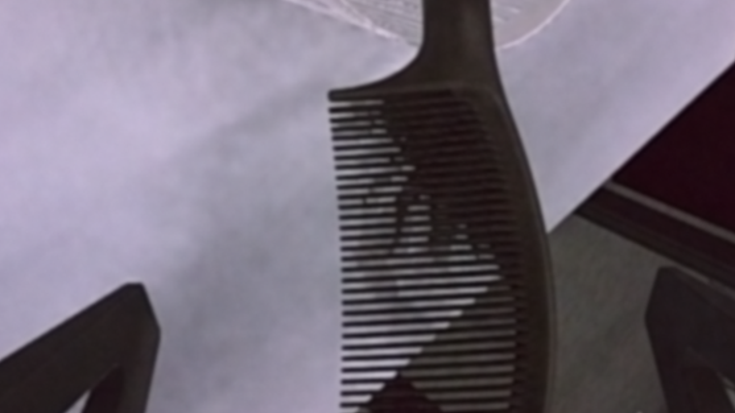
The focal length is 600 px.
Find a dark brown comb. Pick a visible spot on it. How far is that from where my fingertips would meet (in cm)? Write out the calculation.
Where the fingertips would meet: pixel (402, 299), depth ≈ 11.2 cm
Dark brown comb: pixel (473, 115), depth ≈ 15.1 cm
Forward = object depth − fingertip depth = 15.1 − 11.2 = 3.9 cm
Right of the fingertips ≈ 1.8 cm
Down from the fingertips ≈ -4.0 cm
Total distance = √(forward² + right² + down²) = √(3.9² + 1.8² + (-4.0)²) = 5.9 cm
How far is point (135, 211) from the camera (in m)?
0.231
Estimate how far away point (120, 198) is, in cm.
22.5
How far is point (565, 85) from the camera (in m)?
0.407
